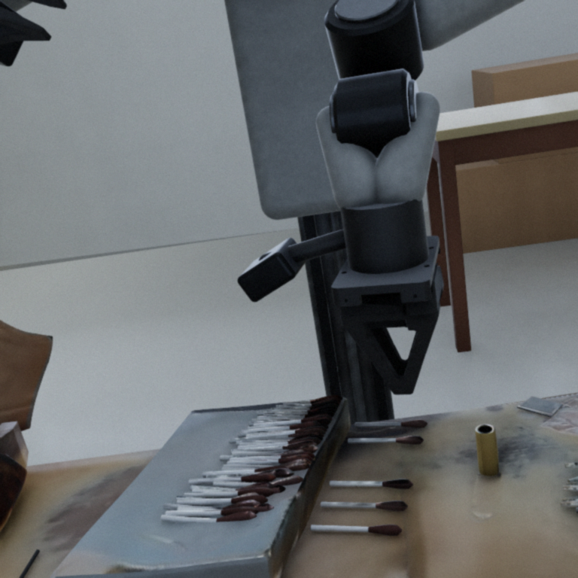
[request] Work out how far the brown-tipped white stick at (270, 478) is from the camera's viewpoint. I need it in m.
[reply] 0.449 m
[request] Tell me if point (451, 165) is farther away than the brass cylinder at (490, 449). Return a boolean.
[reply] true
[request] When you look at this photo, can you tell me which of the two, point (285, 564) or point (569, 138), is positioned farther away from the camera that took it?
[reply] point (569, 138)
[request] Point (265, 160): more than 1.3 m from the lens or not? Return a boolean.
[reply] false
[request] Let me know the depth of point (215, 577). I need it in m.
[reply] 0.384 m
[request] Less than 0.24 m from the camera: is that where point (137, 555) is? Return a boolean.
[reply] false
[request] i need the depth for point (372, 171)
I need it in m.
[reply] 0.465 m
[request] In three-dimensional space, how far apart are the brown-tipped white stick at (270, 478) and the brass cylinder at (490, 449), in m?
[reply] 0.144 m
